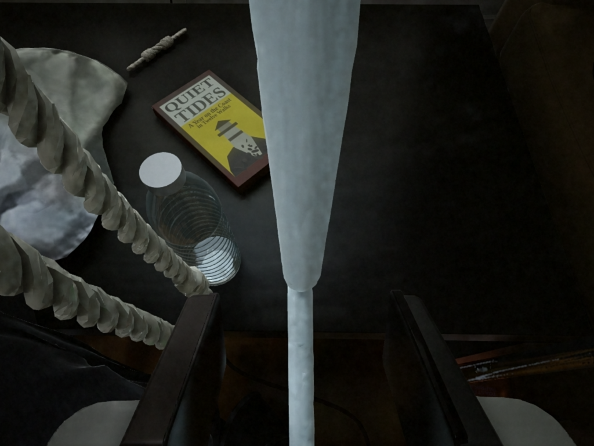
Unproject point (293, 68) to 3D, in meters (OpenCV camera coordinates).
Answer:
(0.000, -0.010, 0.023)

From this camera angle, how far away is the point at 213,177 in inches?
19.40

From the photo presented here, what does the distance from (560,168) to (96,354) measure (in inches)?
26.56

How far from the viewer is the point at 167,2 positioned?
1.04m

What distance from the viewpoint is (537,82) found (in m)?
0.62

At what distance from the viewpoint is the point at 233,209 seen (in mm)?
472

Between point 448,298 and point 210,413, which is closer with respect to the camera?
point 210,413

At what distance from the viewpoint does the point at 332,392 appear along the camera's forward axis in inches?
31.09

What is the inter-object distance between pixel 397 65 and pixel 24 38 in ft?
2.03

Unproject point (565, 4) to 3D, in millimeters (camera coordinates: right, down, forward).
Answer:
(482, -392, 659)

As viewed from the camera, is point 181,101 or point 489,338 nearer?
point 489,338

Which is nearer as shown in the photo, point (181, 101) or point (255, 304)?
point (255, 304)

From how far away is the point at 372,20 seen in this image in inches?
24.83

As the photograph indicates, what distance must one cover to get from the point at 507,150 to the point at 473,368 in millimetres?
301

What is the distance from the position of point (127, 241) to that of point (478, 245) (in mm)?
425

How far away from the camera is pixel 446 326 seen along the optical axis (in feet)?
1.34

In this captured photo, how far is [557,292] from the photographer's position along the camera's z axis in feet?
1.39

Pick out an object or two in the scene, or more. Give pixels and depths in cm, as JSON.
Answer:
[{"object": "knotted cord", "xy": [144, 54], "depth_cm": 57.4}, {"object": "chrome clothes rack", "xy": [582, 355], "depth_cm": 30.2}, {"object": "white hanger", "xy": [317, 74], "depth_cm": 2.3}, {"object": "yellow book", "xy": [220, 119], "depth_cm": 51.0}]
